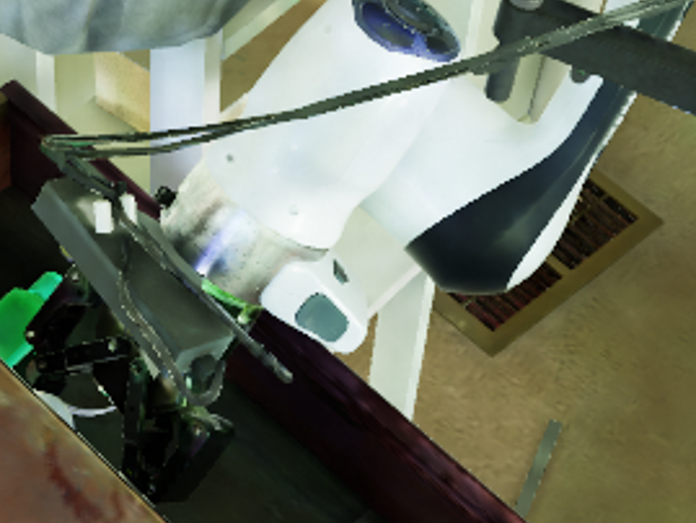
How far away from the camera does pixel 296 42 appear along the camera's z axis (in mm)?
1109

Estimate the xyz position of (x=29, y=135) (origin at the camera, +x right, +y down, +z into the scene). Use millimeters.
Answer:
(-205, -81, 1331)

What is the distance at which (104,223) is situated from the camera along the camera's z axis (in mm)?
1089

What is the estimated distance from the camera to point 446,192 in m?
1.163

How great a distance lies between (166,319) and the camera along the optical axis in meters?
1.068

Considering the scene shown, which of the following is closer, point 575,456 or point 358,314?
point 358,314

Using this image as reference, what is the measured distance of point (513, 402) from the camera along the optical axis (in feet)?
7.014

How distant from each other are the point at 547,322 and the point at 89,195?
1.149m

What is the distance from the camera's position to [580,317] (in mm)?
2216

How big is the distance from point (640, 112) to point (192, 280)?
1.406 m

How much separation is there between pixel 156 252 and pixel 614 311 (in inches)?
47.46

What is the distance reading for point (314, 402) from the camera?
49.01 inches

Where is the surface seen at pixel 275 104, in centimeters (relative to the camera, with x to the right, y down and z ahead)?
(-3.8, -8.3, 110.4)

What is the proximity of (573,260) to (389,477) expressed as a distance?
1.065 metres

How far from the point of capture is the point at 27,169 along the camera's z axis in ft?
4.462

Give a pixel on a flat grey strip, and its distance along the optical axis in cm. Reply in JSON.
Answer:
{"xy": [557, 425], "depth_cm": 212.0}
